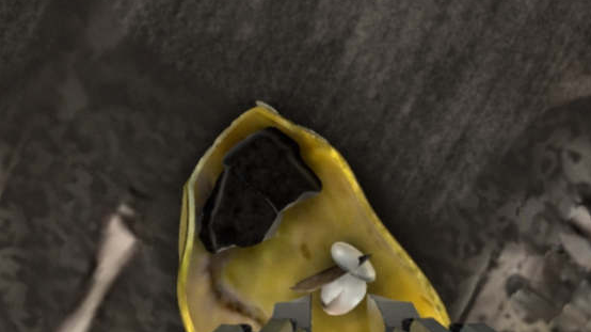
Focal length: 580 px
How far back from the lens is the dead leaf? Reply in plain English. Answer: It's about 234mm away.
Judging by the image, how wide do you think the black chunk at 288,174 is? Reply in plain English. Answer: 35mm or so.
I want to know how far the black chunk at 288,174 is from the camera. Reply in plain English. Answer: About 219mm from the camera.
